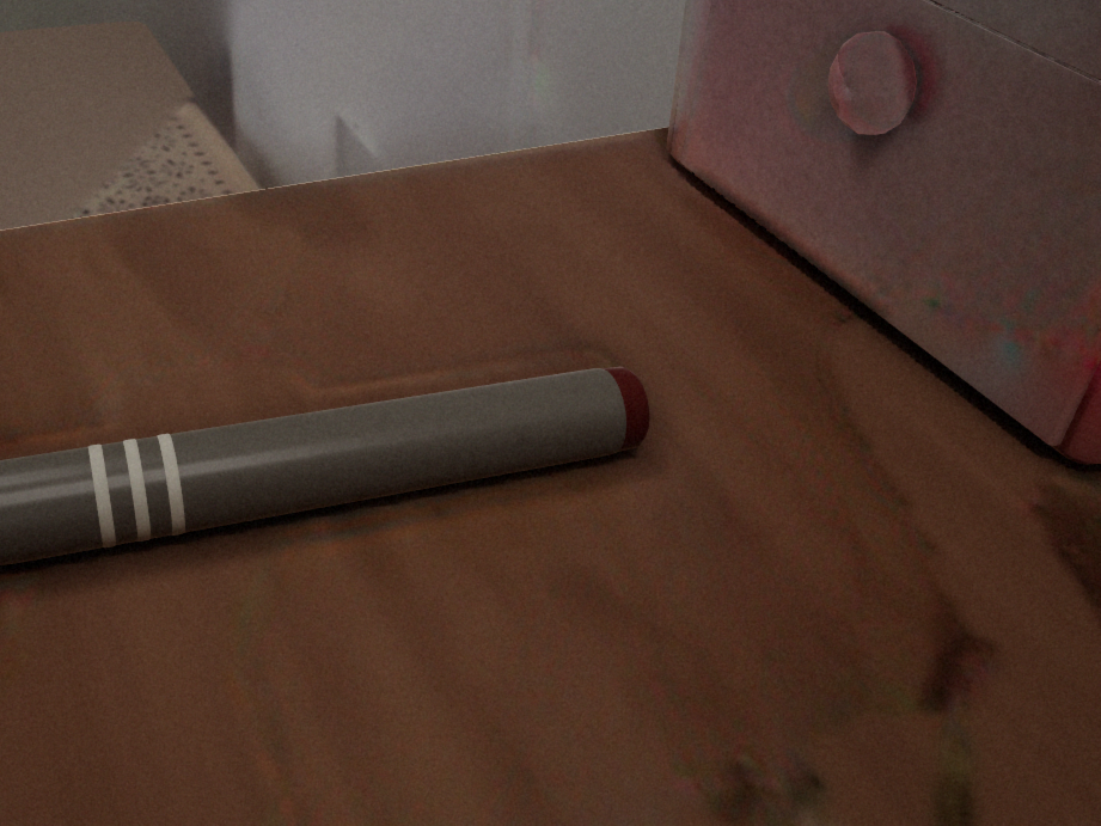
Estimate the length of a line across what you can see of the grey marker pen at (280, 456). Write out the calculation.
Physical size ≈ 1.2 cm
Edges: (274, 418), (291, 512)
Size in pixels = √((291 − 274)² + (512 − 418)²) = 96 px
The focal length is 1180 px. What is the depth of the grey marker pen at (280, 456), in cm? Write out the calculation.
Distance from the camera = focal length × physical size / size in pixels = 1180 × 1.2 / 96 = 14.8 cm
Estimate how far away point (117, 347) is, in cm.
17.5
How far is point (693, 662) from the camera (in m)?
0.136
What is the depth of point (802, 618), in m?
0.143
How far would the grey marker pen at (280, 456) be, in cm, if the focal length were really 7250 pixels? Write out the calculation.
Distance from the camera = focal length × physical size / size in pixels = 7250 × 1.2 / 96 = 90.6 cm
